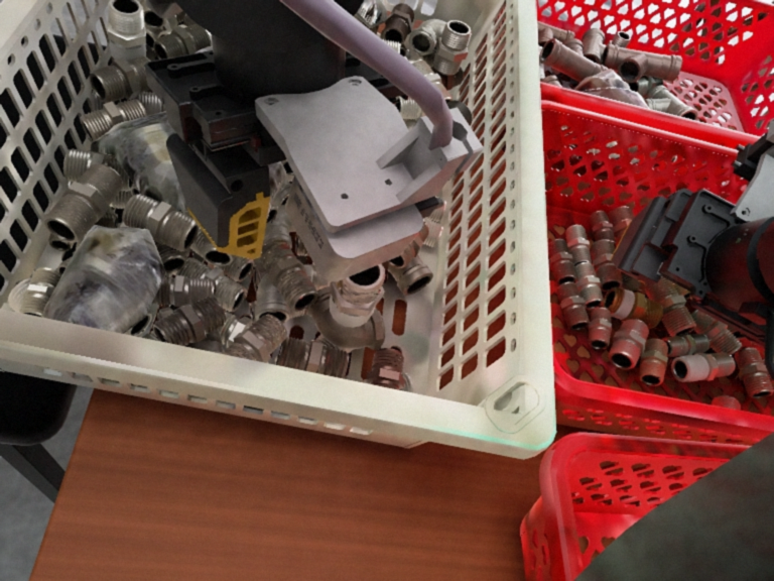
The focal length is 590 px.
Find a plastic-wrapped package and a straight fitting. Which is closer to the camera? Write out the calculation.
Plastic-wrapped package: at (124, 261), depth ≈ 31.6 cm
Straight fitting: at (278, 250), depth ≈ 35.3 cm
Comparison: 31.6 < 35.3
Answer: plastic-wrapped package
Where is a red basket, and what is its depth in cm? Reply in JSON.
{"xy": [576, 459], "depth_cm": 31.3}
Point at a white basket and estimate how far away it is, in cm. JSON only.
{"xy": [512, 389], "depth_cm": 28.9}
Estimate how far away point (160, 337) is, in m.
0.31
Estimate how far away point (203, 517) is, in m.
0.33
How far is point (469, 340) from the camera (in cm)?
43.5
